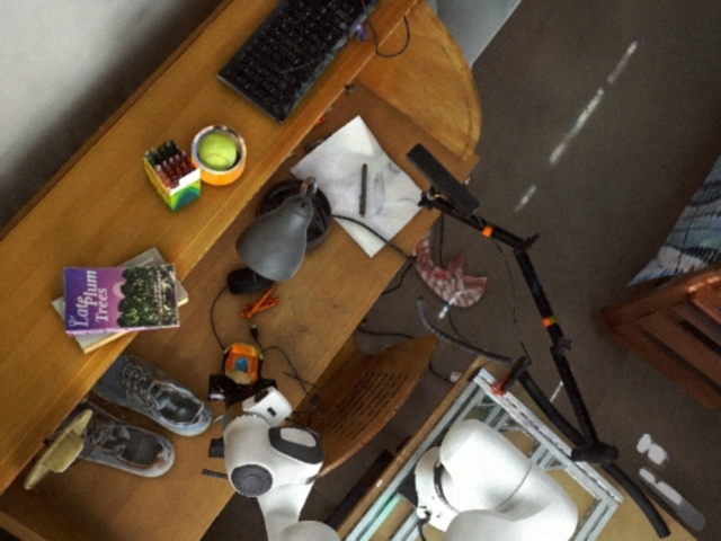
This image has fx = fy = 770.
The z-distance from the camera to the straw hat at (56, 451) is 1.12 m.
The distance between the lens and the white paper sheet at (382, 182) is 1.84 m.
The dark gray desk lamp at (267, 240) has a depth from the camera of 1.35 m.
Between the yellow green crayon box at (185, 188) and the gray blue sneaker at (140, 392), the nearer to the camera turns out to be the yellow green crayon box.
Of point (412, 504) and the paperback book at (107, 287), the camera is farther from point (412, 504).
